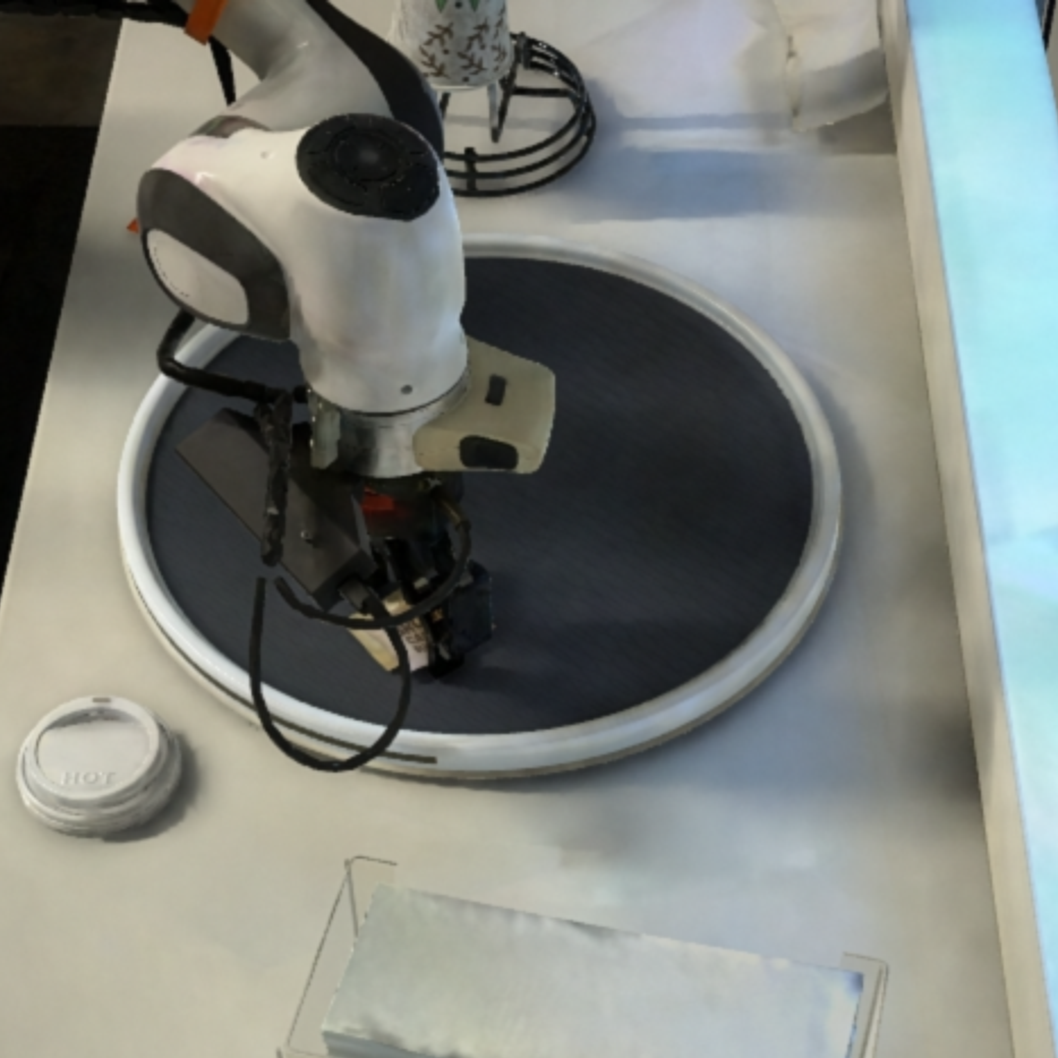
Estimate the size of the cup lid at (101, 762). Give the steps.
Physical span ≈ 9.1 cm
Endpoints: (18, 762), (178, 762)
Span in pixels = 178 - 18 = 160 px
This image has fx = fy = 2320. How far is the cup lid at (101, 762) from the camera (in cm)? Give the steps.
Depth = focal length * physical span / span in pixels = 2320 * 9.1 / 160 = 131.9 cm
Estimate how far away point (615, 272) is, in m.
1.59
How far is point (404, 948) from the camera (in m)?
1.06
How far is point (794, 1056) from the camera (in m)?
1.03
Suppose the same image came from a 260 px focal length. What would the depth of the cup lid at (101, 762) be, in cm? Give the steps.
Depth = focal length * physical span / span in pixels = 260 * 9.1 / 160 = 14.8 cm
